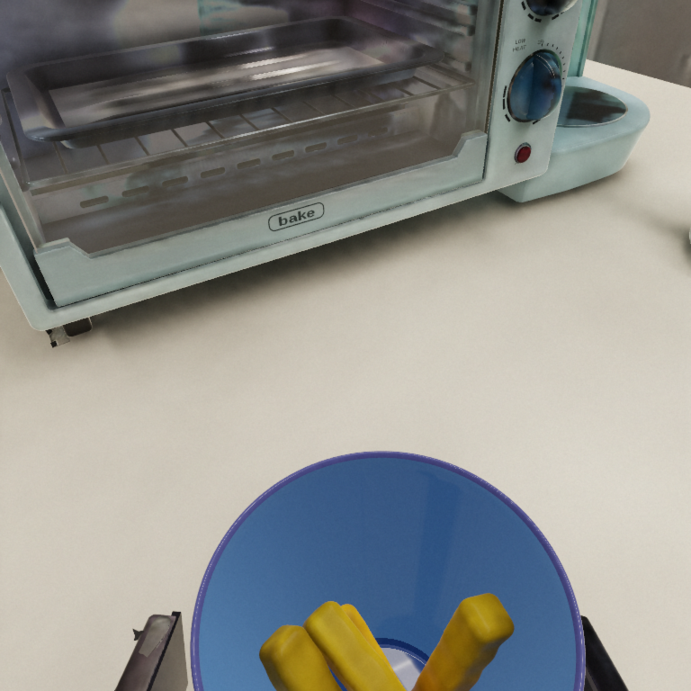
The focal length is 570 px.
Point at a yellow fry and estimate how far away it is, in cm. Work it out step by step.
Location: (293, 660)
Endpoints: (270, 681), (321, 653)
Size in pixels = √((321 - 270)² + (681 - 653)²) = 58 px
Physical size ≈ 1.4 cm
Depth = focal length · physical size / size in pixels = 570 · 1.4 / 58 = 13.8 cm
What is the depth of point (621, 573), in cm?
20.2
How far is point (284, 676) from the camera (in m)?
0.141
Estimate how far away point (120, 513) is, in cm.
22.7
